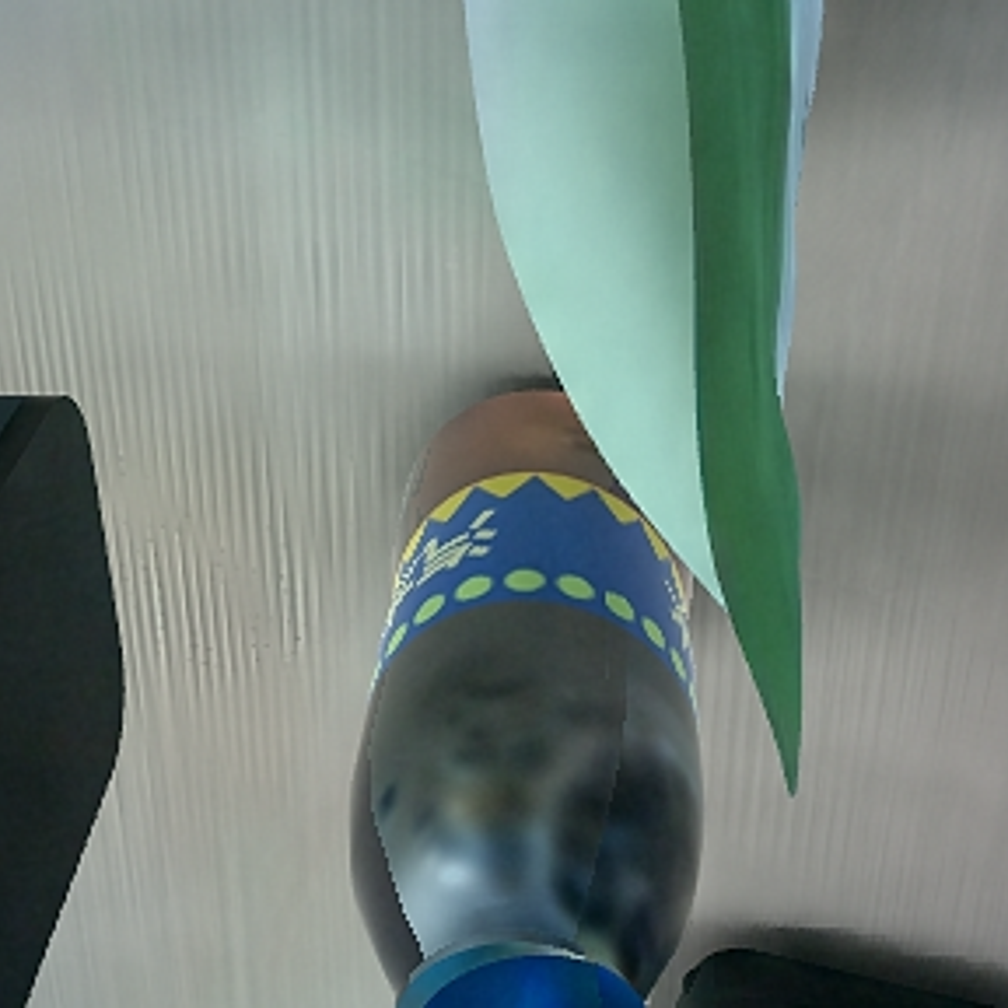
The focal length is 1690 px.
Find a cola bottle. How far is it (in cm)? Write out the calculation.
Position in the image: (516, 603)
Edge pixels: (368, 701), (696, 691)
Span in pixels = sqrt((696 - 368)^2 + (701 - 691)^2) = 328 px
Real span ≈ 5.2 cm
Distance = focal length * real span / span in pixels = 1690 * 5.2 / 328 = 26.8 cm
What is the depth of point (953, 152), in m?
0.31
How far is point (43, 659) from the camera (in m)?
0.08
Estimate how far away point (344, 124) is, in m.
0.31
